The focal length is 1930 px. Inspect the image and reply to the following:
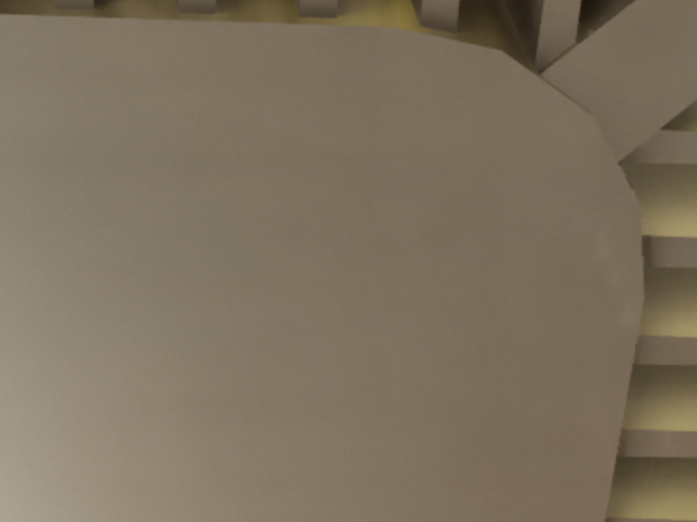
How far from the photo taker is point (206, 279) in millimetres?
62

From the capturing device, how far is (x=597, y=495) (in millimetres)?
68

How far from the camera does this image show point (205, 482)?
66 mm

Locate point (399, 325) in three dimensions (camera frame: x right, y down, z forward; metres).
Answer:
(0.002, 0.002, 0.064)

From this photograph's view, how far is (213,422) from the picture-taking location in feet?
0.213

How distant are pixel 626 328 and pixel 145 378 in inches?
0.63

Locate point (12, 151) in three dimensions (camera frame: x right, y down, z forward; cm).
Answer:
(-1.0, -0.3, 6.0)

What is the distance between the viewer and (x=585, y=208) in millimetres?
62

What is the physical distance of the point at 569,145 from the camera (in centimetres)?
6.1

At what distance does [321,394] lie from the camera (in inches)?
2.55

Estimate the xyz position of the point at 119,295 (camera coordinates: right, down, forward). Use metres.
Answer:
(-0.007, 0.001, 0.062)

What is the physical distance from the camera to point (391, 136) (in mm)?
61

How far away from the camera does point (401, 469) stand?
0.218 feet
